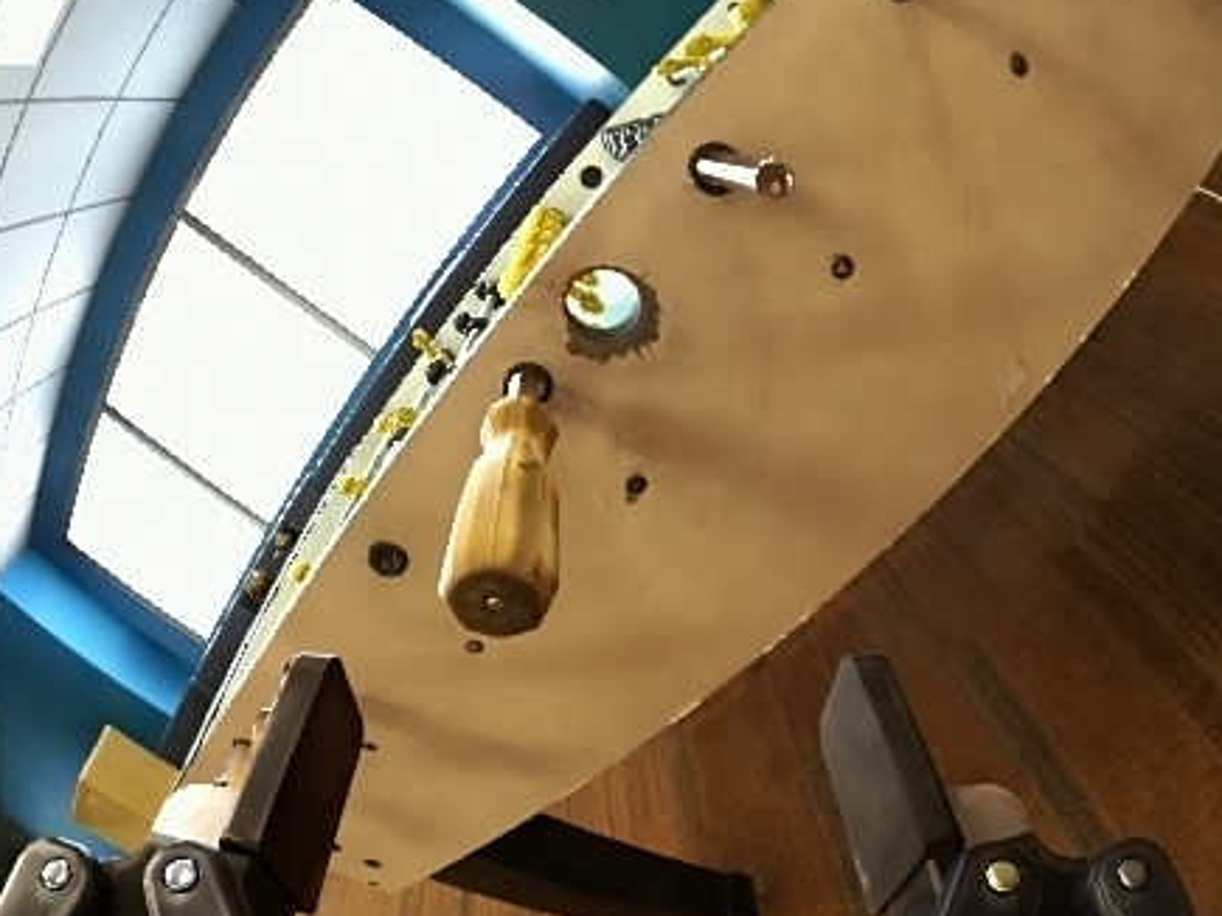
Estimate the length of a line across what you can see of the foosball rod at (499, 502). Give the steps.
Real size ≈ 3.3 cm
Edges: (464, 493), (558, 517)
Apparent size = sqrt((558 - 464)^2 + (517 - 493)^2) = 97 px
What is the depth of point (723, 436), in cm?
35.9
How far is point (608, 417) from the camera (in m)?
0.35
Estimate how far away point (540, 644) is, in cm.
42.6
